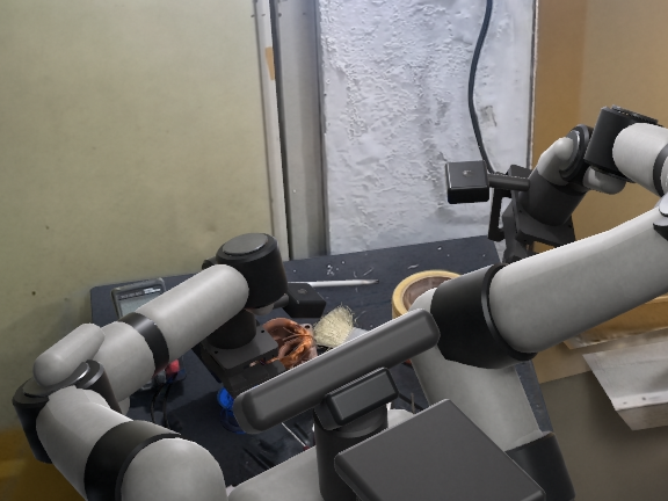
### So how far away from us is the dark cable @ (471, 109) in this picture? In m, please. Just the number.
2.36

### Depth-wise, point (190, 191) or point (115, 407): which comes first?
point (115, 407)

### Which is nearer to us in this shot, point (502, 327) or point (246, 14)?
point (502, 327)

### Please verify whether the lens is less than 0.9 metres from point (55, 356). Yes or no?
no

